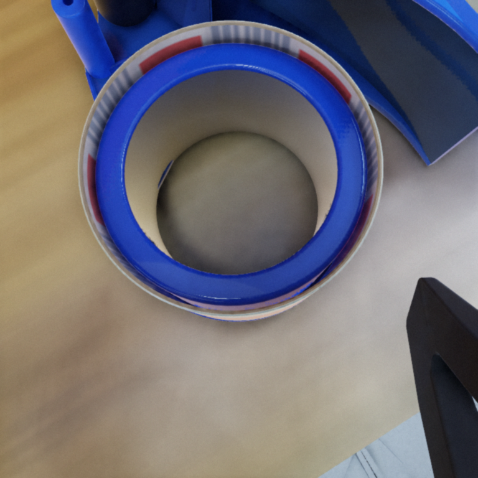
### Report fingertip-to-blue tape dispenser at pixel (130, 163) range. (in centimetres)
6

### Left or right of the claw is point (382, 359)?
right

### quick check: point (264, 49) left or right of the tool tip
right

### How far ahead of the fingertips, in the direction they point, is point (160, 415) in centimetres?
2

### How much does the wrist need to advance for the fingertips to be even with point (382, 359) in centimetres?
4

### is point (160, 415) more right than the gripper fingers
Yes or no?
No.

